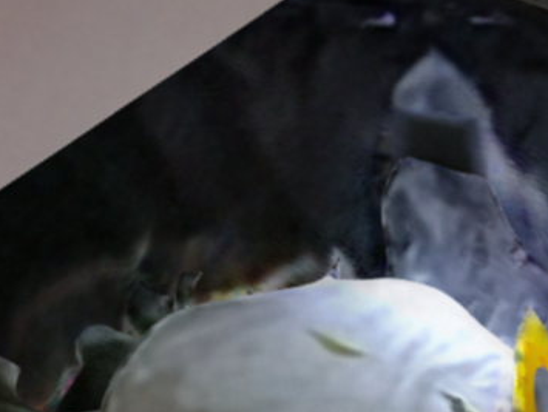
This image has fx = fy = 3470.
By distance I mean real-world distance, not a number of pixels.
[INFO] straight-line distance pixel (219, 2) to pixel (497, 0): 41.1 centimeters
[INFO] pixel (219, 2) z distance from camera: 39.0 centimeters
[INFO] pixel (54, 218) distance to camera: 81.2 centimeters
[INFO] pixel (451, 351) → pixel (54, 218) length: 11.3 centimeters
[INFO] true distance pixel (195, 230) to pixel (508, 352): 11.4 centimeters
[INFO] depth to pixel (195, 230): 83.7 centimeters
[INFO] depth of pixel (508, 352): 75.1 centimeters
